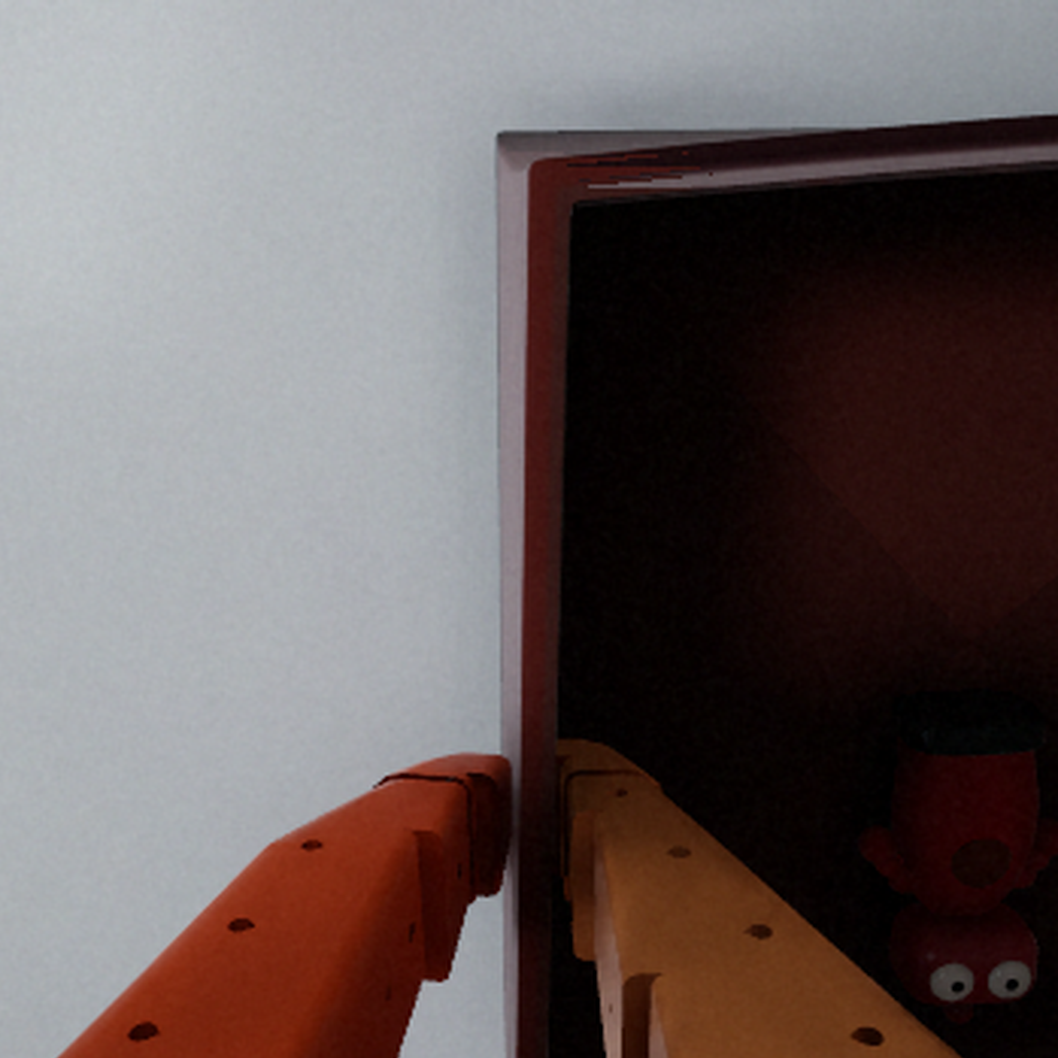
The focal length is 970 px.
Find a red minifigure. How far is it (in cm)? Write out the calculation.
Position in the image: (947, 826)
Endpoints: (925, 1002), (997, 691)
Span in the image = √((997 - 925)² + (1002 - 691)²) = 319 px
True span ≈ 4.0 cm
Depth = focal length × true span / span in the image = 970 × 4.0 / 319 = 12.2 cm
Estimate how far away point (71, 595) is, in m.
0.134
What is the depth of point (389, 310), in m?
0.120
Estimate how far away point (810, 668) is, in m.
0.125
